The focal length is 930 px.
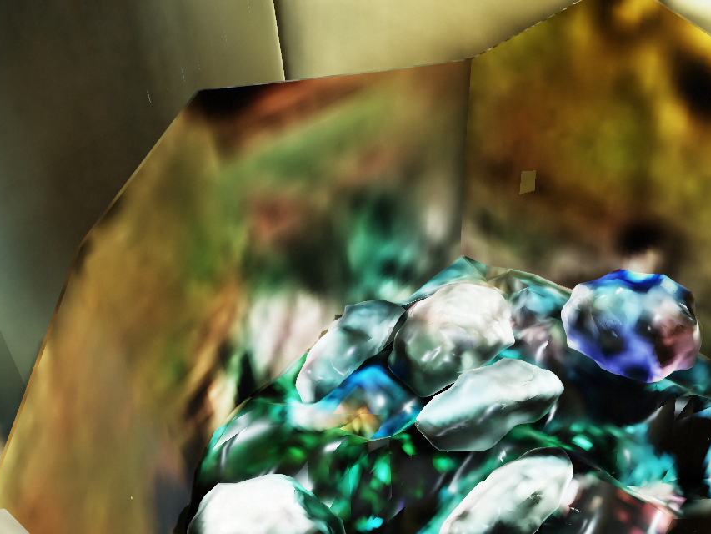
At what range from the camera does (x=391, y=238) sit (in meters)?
0.50

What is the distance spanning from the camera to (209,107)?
0.38 m

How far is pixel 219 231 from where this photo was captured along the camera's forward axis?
412 millimetres

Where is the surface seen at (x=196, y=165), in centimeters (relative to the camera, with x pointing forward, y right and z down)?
(38.5, -6.6, -4.2)

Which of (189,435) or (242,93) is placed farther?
(189,435)

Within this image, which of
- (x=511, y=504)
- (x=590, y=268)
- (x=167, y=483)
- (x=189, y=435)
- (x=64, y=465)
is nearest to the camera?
(x=64, y=465)

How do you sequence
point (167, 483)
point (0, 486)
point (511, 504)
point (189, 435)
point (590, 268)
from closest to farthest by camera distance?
point (0, 486) < point (511, 504) < point (167, 483) < point (189, 435) < point (590, 268)

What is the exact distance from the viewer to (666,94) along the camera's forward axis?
0.41 m

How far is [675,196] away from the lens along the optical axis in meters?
0.44

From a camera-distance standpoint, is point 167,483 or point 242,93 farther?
point 167,483

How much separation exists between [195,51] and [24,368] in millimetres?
180

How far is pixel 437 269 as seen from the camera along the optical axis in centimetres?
55.4

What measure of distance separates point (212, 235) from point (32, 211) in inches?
3.37

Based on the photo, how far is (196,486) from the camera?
44.6 centimetres

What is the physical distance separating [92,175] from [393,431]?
0.19 metres

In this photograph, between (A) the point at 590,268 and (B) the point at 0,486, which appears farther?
(A) the point at 590,268

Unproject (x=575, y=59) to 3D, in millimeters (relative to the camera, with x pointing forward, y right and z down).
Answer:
(430, 102, -96)

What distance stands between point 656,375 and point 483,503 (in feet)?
0.38

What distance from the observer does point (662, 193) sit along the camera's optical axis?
0.45 m

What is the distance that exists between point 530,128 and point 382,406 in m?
0.16

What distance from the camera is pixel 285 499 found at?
375 millimetres

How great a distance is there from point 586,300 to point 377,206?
0.12 m

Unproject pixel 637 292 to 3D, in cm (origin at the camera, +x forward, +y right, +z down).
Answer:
(42.8, 13.0, 1.2)
